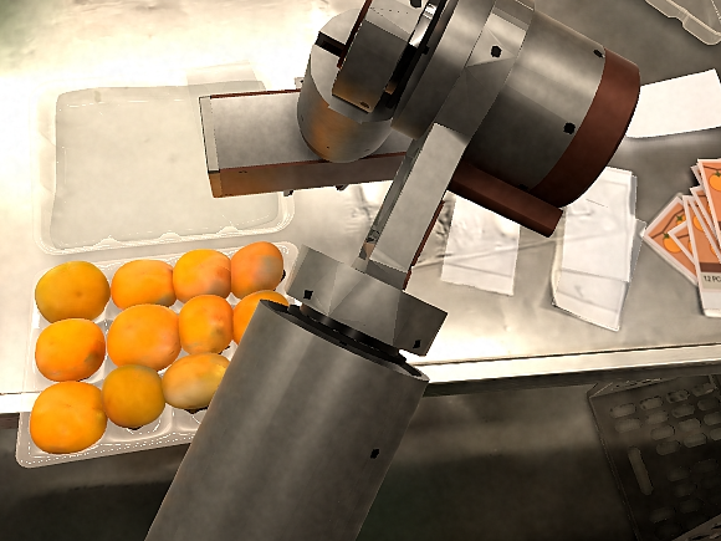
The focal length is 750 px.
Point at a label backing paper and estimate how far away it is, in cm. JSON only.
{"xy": [680, 110], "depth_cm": 76.7}
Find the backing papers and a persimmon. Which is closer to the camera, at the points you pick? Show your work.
Backing papers: at (584, 236), depth ~ 69.9 cm
Persimmon: at (203, 312), depth ~ 56.4 cm
Compare the depths: 56.4 < 69.9
Closer to the camera: persimmon
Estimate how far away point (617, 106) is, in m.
0.273
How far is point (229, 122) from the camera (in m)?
0.415
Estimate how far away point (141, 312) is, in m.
0.557
